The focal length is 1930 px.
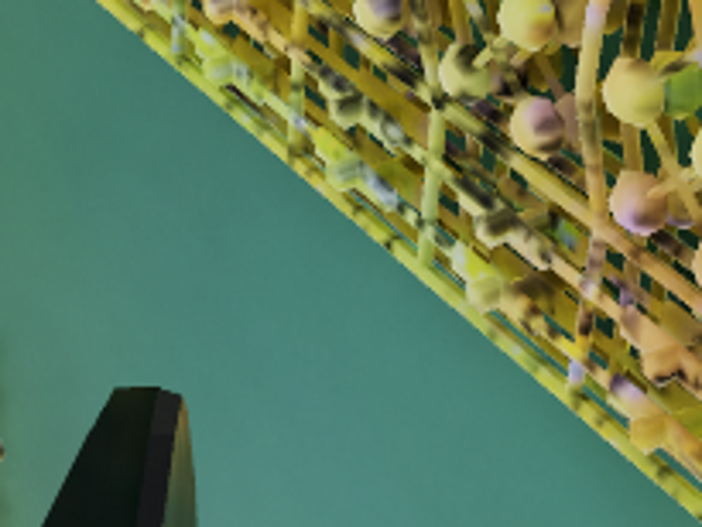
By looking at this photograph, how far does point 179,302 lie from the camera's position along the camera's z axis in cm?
44.1

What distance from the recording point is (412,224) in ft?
1.03

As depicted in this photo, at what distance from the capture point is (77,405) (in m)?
0.52

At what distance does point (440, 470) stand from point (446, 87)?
0.11 meters

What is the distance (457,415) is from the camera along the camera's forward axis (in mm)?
359

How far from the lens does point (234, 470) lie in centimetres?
44.8

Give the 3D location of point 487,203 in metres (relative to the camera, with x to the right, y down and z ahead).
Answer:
(0.021, -0.009, 0.293)

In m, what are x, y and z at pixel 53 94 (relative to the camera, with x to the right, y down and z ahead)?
(-0.070, -0.040, 0.458)

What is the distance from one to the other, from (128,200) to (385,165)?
0.13 metres

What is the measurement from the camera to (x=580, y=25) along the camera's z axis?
25.6 centimetres

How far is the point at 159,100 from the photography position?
41.3cm

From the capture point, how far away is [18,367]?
543 mm

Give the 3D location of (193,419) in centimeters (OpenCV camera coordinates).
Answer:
(-3.7, 3.6, 45.7)

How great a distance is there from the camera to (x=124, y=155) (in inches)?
17.20
